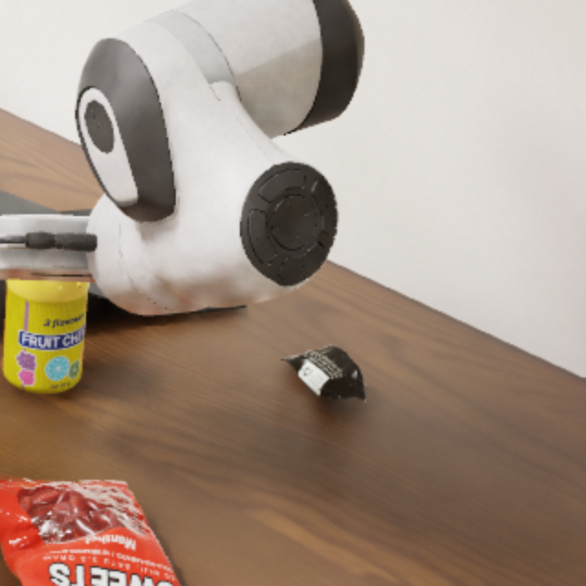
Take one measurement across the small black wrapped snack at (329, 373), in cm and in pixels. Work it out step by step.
Real span ≈ 3.7 cm
Opposite edges: (312, 391), (348, 355)
Span in pixels = √((348 − 312)² + (391 − 355)²) = 51 px
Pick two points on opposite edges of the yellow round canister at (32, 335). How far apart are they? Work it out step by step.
Real span ≈ 5.6 cm
Opposite edges: (4, 334), (84, 339)
Span in pixels = √((84 − 4)² + (339 − 334)²) = 80 px
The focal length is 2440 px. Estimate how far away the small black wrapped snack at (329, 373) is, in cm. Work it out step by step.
Distance = focal length × real span ÷ span in pixels = 2440 × 3.7 ÷ 51 = 177.0 cm
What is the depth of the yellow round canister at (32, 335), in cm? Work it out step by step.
Distance = focal length × real span ÷ span in pixels = 2440 × 5.6 ÷ 80 = 170.8 cm
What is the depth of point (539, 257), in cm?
190.3
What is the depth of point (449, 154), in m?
1.944
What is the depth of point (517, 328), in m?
1.937
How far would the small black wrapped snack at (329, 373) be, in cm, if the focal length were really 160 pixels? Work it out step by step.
Distance = focal length × real span ÷ span in pixels = 160 × 3.7 ÷ 51 = 11.6 cm
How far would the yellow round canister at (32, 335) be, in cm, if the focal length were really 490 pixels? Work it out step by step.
Distance = focal length × real span ÷ span in pixels = 490 × 5.6 ÷ 80 = 34.3 cm
